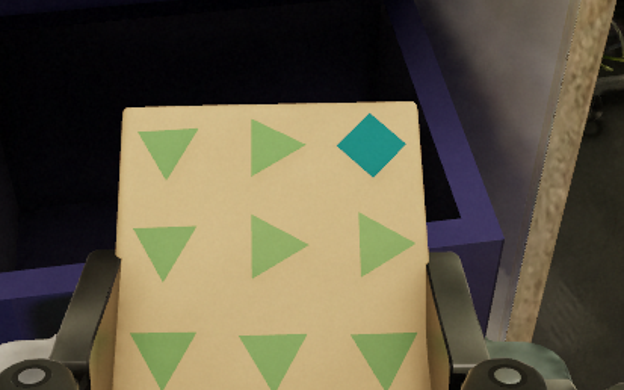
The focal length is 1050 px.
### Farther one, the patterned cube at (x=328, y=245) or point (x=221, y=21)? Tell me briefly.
I think point (x=221, y=21).

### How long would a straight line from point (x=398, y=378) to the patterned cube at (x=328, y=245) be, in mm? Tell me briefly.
The distance is about 26 mm.

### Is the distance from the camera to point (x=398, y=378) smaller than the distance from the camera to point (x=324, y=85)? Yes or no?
Yes

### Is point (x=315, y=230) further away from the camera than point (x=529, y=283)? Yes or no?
No

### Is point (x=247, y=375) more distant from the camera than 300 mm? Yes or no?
No

